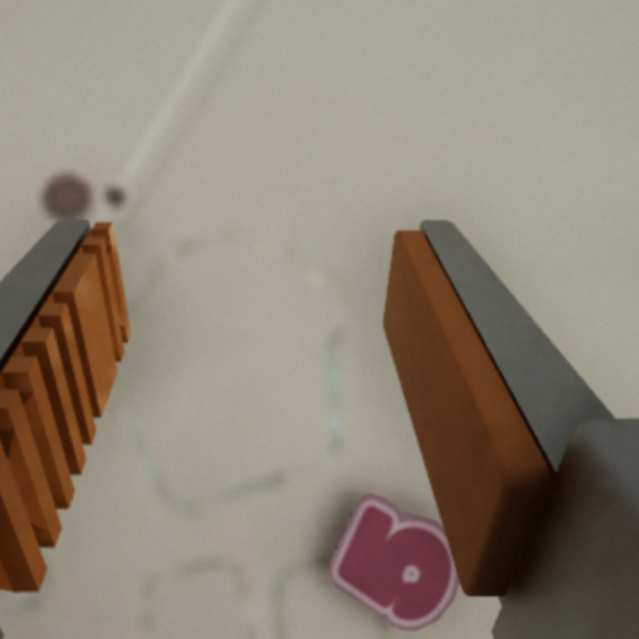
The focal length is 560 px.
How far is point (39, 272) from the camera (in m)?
0.057
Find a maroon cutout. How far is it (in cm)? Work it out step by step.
Position in the image: (389, 579)
Opposite edges: (339, 540), (455, 591)
Span in pixels = sqrt((455 - 339)**2 + (591 - 540)**2) = 127 px
Actual span ~ 2.4 cm
Distance from the camera = focal length * actual span / span in pixels = 560 * 2.4 / 127 = 10.6 cm
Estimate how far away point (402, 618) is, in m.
0.106
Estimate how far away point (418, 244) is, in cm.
6.4
